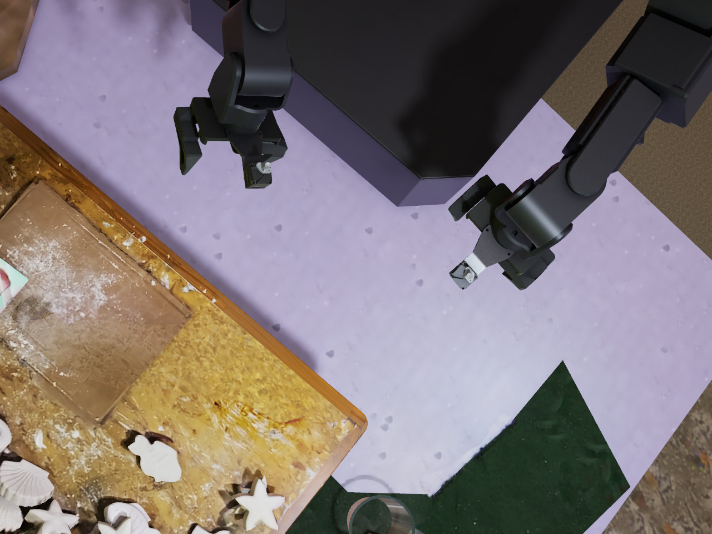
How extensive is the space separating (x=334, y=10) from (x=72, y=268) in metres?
0.58

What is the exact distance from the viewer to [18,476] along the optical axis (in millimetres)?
1242

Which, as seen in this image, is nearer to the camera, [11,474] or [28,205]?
[11,474]

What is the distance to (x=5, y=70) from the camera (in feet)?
5.45

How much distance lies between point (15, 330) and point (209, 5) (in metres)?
0.60

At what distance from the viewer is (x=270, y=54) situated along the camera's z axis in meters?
1.08

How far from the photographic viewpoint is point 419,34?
1.54 m

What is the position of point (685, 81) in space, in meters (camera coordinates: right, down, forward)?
(0.370, -0.208, 1.073)

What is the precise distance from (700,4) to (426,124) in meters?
0.51

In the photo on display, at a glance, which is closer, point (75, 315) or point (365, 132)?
point (75, 315)

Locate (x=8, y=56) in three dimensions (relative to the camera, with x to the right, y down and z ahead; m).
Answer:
(-0.603, -0.365, 1.658)

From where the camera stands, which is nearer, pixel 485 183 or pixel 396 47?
pixel 485 183

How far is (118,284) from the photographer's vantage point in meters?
1.33

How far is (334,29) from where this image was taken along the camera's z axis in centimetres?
151.8

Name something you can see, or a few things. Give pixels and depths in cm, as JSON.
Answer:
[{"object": "brown mat", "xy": [112, 329], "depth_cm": 132.1}, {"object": "green square slab", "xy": [16, 276], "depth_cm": 129.3}, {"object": "clear cup", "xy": [406, 524], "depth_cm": 158.0}, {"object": "starfish", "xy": [42, 522], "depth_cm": 122.8}, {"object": "white fish cast", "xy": [158, 464], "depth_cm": 128.6}]

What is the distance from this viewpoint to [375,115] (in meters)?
1.51

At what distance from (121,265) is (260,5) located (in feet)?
1.48

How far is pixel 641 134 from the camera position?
1098mm
